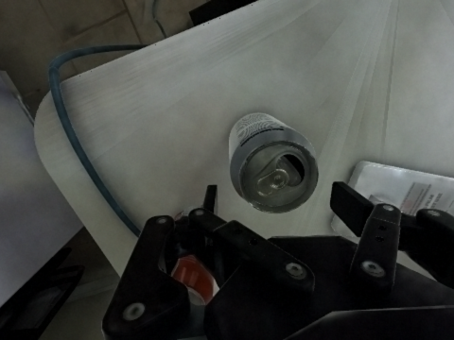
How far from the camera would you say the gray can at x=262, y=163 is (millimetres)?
143 millimeters
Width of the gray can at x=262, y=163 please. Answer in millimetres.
59 millimeters
